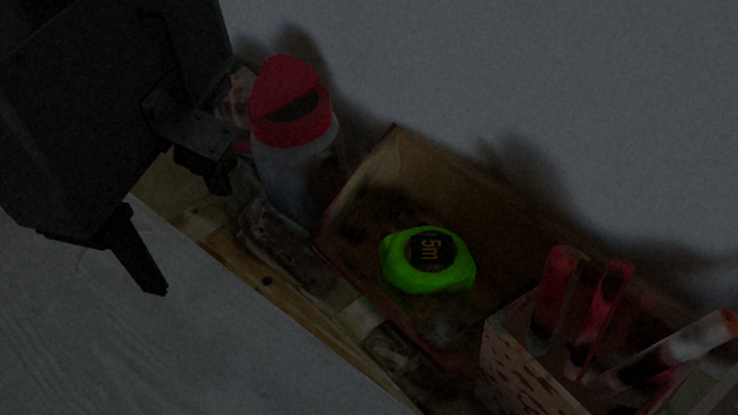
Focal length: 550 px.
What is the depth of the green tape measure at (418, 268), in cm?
40.4
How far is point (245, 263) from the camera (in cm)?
44.1
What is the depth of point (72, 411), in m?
0.342
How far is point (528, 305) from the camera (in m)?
0.316
